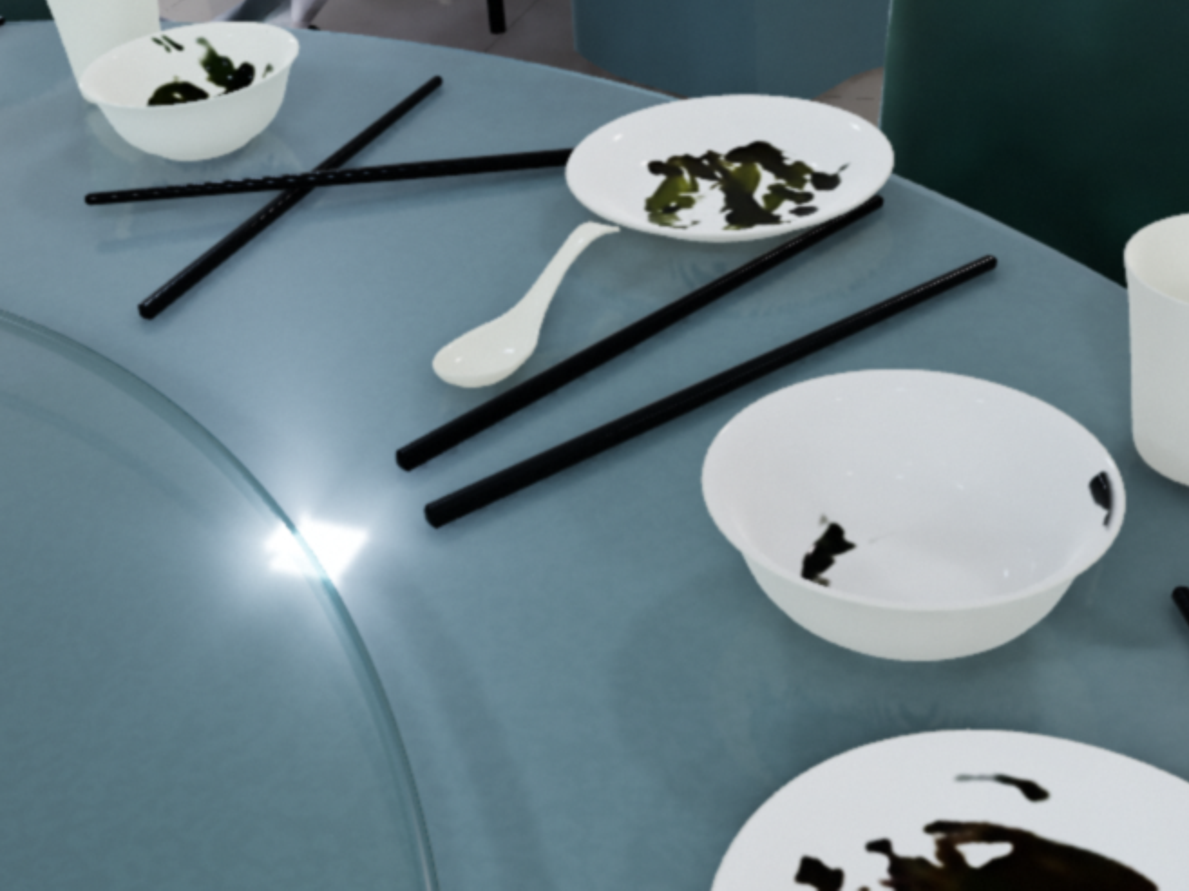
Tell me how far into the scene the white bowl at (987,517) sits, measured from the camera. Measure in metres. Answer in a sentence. The white bowl at (987,517) sits about 0.509 meters away.
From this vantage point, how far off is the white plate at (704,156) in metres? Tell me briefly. Somewhere near 0.772 meters.
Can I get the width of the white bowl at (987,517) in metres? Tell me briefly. 0.112 meters, roughly.
